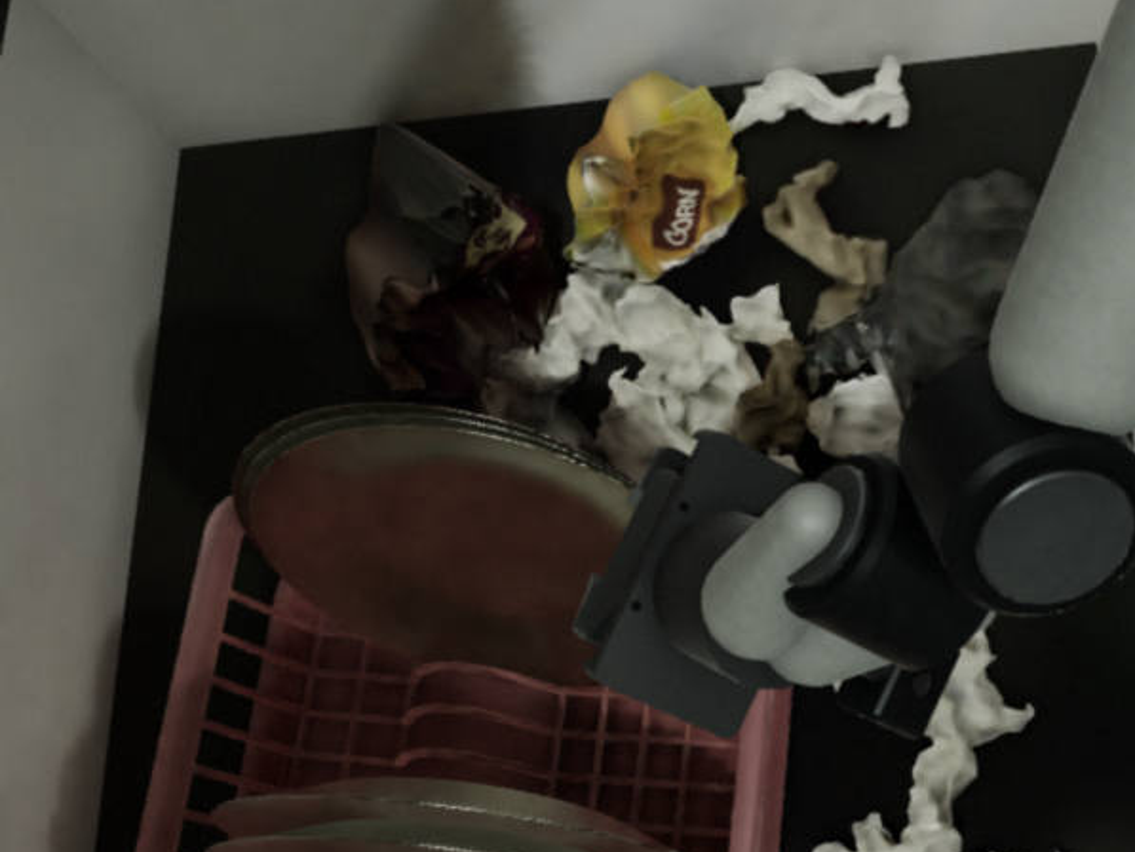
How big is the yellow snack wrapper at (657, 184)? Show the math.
Real size ≈ 12.4 cm
Opposite edges: (598, 273), (714, 99)
Size in pixels = sqrt((714 - 598)^2 + (273 - 99)^2) = 209 px
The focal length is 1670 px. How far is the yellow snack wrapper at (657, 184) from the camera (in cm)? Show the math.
Depth = focal length * real size / size in pixels = 1670 * 12.4 / 209 = 99.1 cm
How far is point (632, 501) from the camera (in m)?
0.69
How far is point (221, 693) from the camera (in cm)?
98.0
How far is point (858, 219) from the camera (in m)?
1.01
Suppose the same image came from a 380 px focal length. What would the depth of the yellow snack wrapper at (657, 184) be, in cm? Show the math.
Depth = focal length * real size / size in pixels = 380 * 12.4 / 209 = 22.5 cm
